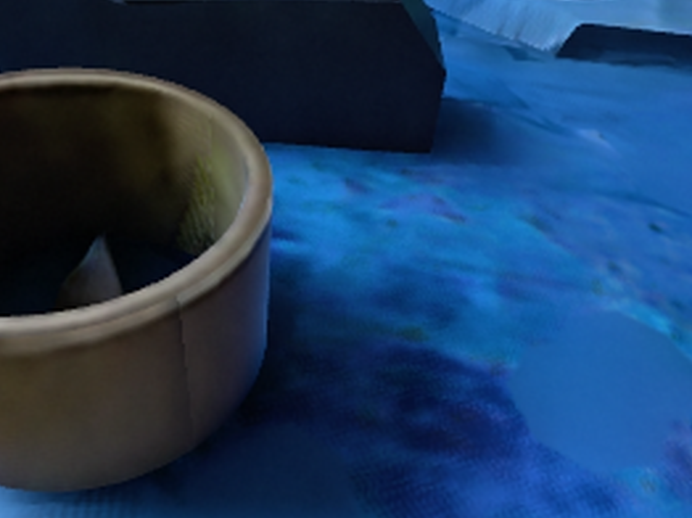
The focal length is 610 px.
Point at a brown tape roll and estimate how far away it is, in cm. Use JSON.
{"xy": [128, 416], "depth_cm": 11.0}
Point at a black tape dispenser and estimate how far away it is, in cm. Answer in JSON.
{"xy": [305, 70], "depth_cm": 19.8}
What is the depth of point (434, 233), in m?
0.19
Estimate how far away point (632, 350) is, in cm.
15.8
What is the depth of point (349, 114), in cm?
20.7
